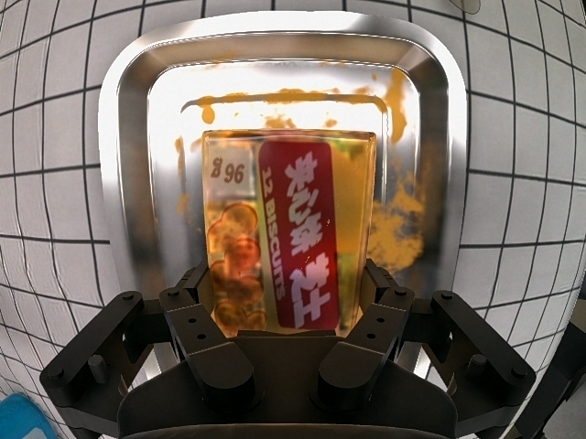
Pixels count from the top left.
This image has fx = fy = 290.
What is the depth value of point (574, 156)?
5.8 in.
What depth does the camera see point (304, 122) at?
5.4 in.
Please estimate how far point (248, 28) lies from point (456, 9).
5.0 in.
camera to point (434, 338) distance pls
3.9 in.
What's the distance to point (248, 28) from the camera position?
4.4 in.
